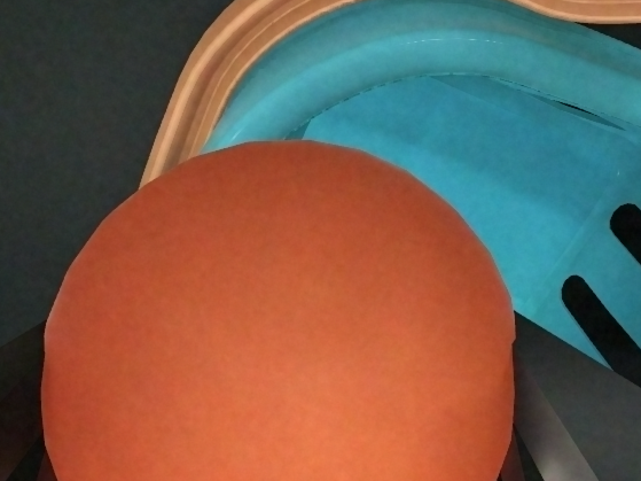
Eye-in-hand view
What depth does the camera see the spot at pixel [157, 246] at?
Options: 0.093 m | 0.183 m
0.093 m
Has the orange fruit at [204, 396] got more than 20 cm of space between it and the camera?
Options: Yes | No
No
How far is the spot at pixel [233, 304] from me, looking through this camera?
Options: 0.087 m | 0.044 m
0.087 m
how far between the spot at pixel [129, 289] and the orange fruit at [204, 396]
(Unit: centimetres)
1.4 cm.
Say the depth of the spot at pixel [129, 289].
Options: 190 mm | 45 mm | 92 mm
92 mm
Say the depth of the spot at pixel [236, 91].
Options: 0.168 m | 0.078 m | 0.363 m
0.168 m
